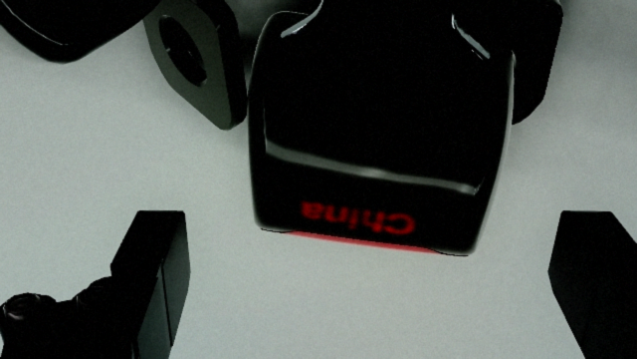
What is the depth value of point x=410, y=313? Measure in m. 0.198 m.
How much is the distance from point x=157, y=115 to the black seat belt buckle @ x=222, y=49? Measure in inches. 1.8 in.
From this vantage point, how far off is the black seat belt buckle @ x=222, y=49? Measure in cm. 11.1 cm.
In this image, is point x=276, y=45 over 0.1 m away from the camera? Yes.
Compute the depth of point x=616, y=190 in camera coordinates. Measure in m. 0.163 m.
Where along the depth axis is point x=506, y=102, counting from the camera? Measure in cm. 11.2 cm.
